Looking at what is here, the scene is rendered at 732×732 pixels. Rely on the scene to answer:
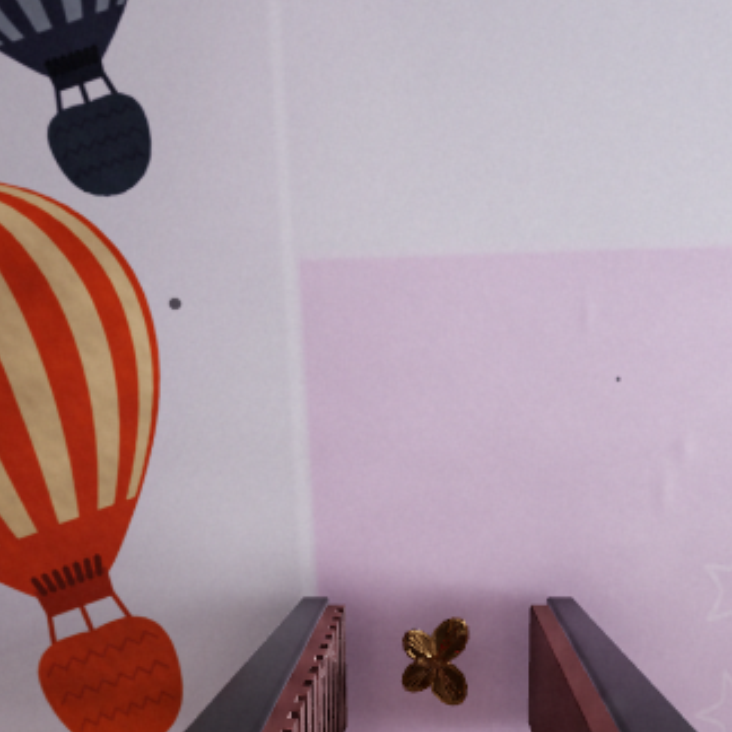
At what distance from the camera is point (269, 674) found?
0.080 metres

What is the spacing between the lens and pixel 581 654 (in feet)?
0.271

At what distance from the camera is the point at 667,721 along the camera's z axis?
63 mm

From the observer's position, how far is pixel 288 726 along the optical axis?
68mm

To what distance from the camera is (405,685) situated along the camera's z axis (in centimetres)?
11.0

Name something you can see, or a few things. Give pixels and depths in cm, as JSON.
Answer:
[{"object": "small bronze charm", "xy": [423, 651], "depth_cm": 11.0}]

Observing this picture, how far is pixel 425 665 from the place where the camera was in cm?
10.9
